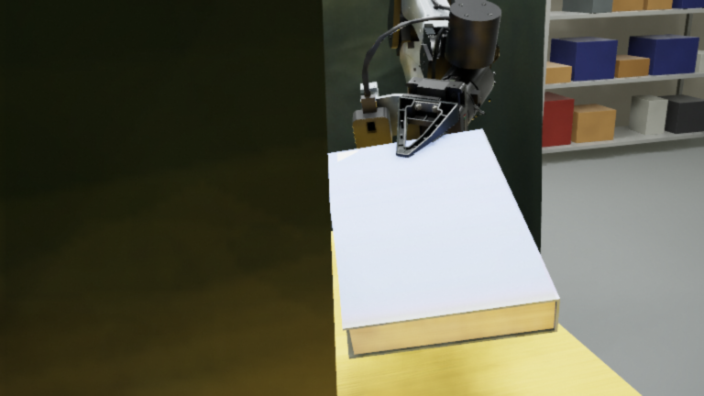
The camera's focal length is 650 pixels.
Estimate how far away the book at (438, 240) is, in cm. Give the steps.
True span ~ 16.0 cm
Endpoints: (335, 254), (528, 229)
Apparent span = sqrt((528 - 335)**2 + (254 - 229)**2) = 195 px
Distance from the camera = focal length * true span / apparent span = 650 * 16.0 / 195 = 53.3 cm
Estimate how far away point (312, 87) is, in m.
0.27
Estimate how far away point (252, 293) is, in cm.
28.8
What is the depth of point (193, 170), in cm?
26.4
